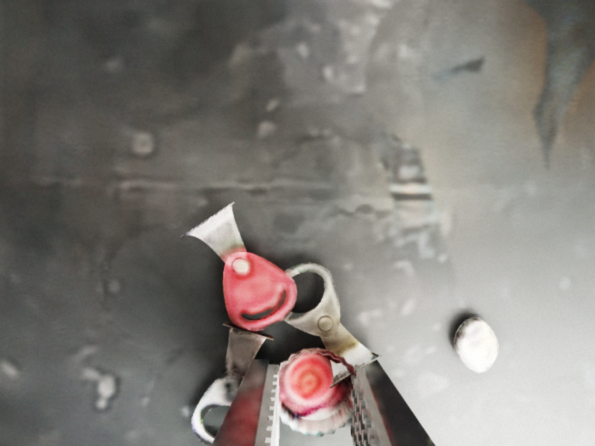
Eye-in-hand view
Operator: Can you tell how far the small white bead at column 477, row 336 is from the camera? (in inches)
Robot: 4.7 inches
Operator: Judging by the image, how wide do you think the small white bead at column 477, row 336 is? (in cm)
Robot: 1.4 centimeters
